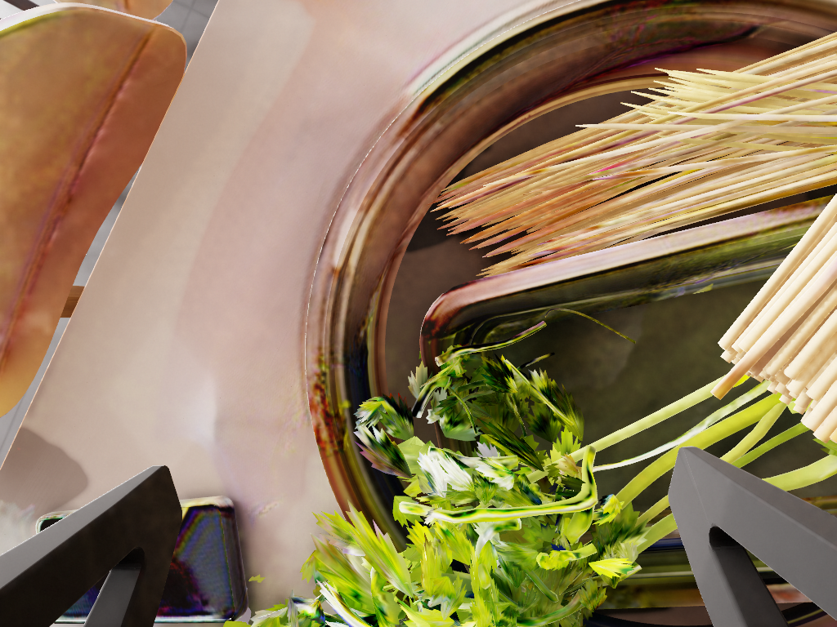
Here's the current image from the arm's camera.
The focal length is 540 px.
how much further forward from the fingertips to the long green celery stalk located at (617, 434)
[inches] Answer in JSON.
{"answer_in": 5.5}
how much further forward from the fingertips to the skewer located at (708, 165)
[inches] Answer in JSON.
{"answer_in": 6.2}
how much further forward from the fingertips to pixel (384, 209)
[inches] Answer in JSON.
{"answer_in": 9.7}
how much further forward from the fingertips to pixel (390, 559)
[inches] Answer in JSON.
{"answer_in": 4.0}
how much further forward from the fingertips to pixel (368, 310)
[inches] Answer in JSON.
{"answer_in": 9.7}
